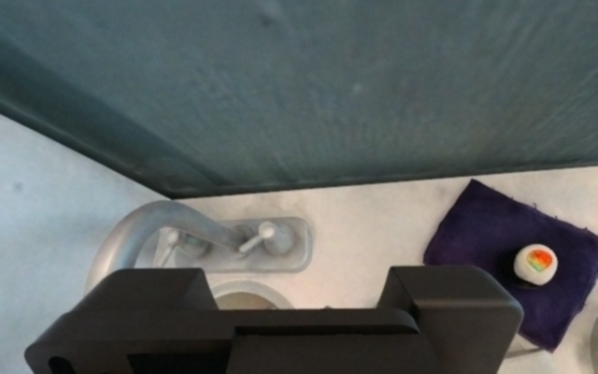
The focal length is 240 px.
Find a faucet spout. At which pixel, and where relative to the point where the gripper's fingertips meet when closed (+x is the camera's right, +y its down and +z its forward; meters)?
[117,257], offset (-0.093, -0.041, -0.025)

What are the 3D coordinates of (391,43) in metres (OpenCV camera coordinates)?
(0.049, -0.076, 0.129)

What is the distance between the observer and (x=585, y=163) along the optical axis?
236 millimetres

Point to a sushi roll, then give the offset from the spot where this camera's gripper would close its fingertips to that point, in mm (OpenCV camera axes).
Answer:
(530,271), offset (176, -13, 36)

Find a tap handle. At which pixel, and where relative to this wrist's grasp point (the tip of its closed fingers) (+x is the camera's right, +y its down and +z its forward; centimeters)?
(277, 244), offset (-2.0, -2.2, 8.5)

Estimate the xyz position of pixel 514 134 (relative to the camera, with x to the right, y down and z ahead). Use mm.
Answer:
(176, -43, 198)

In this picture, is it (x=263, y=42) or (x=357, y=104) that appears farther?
(x=357, y=104)

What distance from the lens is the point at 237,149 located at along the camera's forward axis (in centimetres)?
24.2

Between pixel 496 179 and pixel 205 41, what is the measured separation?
0.943ft

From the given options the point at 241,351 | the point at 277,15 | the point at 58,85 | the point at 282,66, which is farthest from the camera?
the point at 58,85

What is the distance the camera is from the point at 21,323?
18.2 cm

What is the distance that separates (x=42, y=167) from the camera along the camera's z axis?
20.2 cm

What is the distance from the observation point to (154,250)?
1.003ft

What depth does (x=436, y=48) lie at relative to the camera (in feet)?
0.428

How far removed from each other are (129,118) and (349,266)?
9.55 inches

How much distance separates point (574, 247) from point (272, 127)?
0.277 m

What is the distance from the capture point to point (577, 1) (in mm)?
107

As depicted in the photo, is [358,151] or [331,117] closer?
[331,117]

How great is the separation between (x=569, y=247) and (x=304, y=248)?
0.231 metres

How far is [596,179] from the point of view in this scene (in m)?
0.227
